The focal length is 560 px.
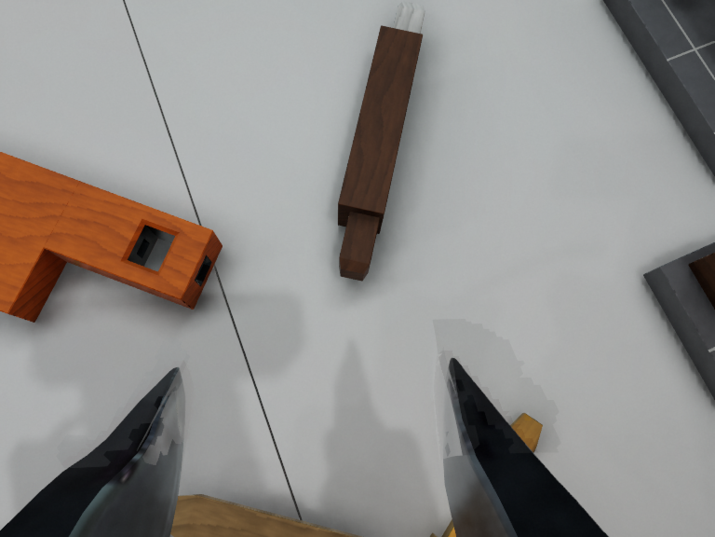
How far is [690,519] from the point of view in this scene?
0.580 feet

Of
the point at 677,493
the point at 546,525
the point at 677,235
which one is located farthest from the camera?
the point at 677,235

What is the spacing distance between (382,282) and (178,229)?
0.069 m

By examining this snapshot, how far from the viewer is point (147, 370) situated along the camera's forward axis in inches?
7.17

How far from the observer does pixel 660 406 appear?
0.185 m

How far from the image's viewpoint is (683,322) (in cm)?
18.4

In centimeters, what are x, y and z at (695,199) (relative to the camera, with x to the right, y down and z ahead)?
(12.3, -2.5, 20.5)

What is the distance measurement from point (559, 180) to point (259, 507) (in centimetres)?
15.1

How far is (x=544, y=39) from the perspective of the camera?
0.724ft

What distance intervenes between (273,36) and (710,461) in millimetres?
212

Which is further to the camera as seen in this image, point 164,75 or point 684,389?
point 164,75

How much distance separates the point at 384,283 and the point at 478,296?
0.106 feet

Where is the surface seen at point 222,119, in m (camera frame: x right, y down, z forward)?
(-0.049, -0.054, 0.206)

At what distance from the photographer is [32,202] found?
0.178 m

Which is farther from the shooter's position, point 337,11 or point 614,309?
point 337,11

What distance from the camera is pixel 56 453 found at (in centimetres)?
17.4

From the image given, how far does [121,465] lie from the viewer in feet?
0.276
